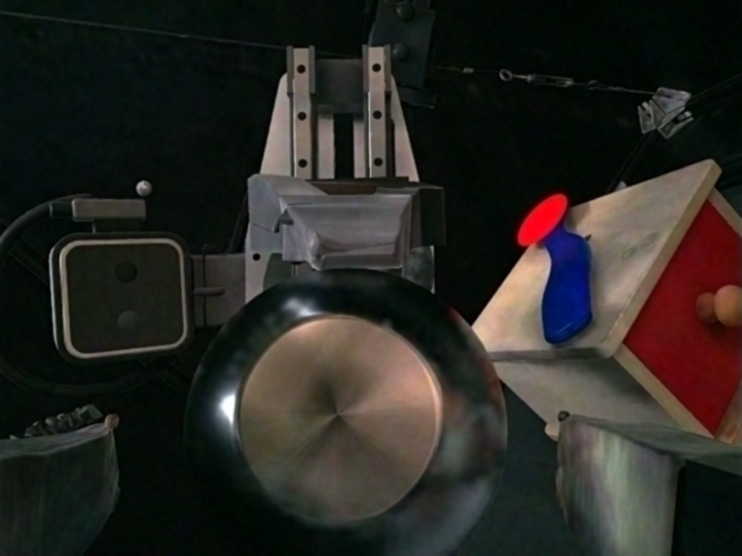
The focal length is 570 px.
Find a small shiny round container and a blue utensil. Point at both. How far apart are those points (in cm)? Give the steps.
Small shiny round container: pixel (397, 452), depth ~ 7.0 cm
Blue utensil: pixel (575, 272), depth ~ 33.3 cm
Difference in the image plane ~ 11.9 cm
Depth difference = 33.3 - 7.0 = 26.3 cm
Distance = sqrt(difference in the image plane**2 + depth difference**2) = sqrt(11.9**2 + 26.3**2) = 28.9 cm
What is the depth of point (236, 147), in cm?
51.5
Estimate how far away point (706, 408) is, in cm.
32.1
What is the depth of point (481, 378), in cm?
8.0
